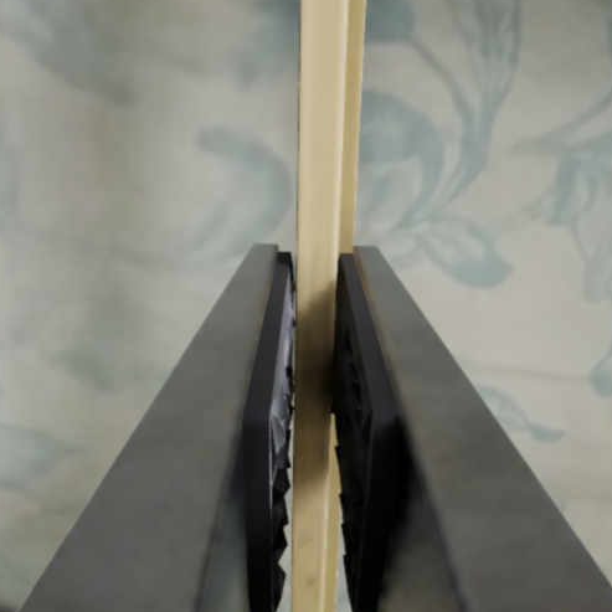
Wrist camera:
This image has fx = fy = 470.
Q: What depth would a depth sensor at the camera report for the spot at pixel x=468, y=554?
[A] 4.0 cm
[B] 2.2 cm
[C] 7.1 cm
A: [B] 2.2 cm
Q: The spot at pixel x=607, y=533 or the spot at pixel x=314, y=539, farther from camera?
[A] the spot at pixel x=314, y=539
[B] the spot at pixel x=607, y=533
A: [B] the spot at pixel x=607, y=533
Q: How far away from the viewer does the spot at pixel x=267, y=236 sit?
[A] 5.6 cm
[B] 26.6 cm
[C] 12.2 cm
A: [C] 12.2 cm
Q: Judging from the image, how far is the spot at pixel x=267, y=236 from the spot at pixel x=50, y=520?
[A] 11.3 cm
[B] 3.1 cm
[C] 5.9 cm
[D] 1.6 cm
A: [A] 11.3 cm
Q: Give me the range from the camera to the spot at pixel x=85, y=387.
[A] 13.4 cm
[B] 28.1 cm
A: [A] 13.4 cm
Q: Depth estimate for the spot at pixel x=50, y=520, please.
[A] 32.2 cm
[B] 14.8 cm
A: [B] 14.8 cm
Q: Guess how far the spot at pixel x=62, y=50 is from the lens.
[A] 22.0 cm
[B] 5.5 cm
[C] 11.1 cm
A: [C] 11.1 cm
Q: How far do you reckon the spot at pixel x=607, y=533 is from the spot at pixel x=85, y=387?
[A] 7.9 cm
[B] 11.7 cm
[C] 17.2 cm
A: [C] 17.2 cm
